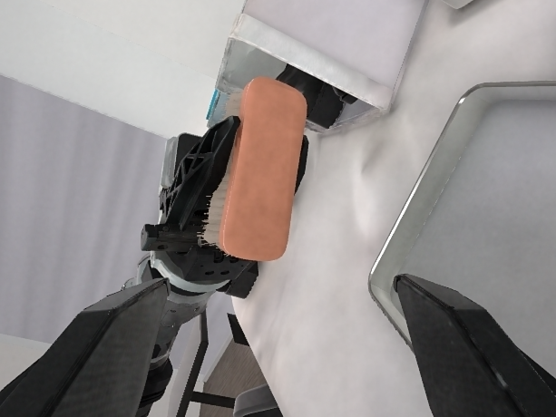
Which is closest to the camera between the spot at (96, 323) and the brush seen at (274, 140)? The spot at (96, 323).
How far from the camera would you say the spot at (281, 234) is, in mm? 167 mm.
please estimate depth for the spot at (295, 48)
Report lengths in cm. 31.8 cm.
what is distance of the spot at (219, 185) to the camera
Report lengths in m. 0.170 m.
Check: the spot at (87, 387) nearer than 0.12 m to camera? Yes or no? Yes.
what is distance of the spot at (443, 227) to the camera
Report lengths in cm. 22.5 cm.
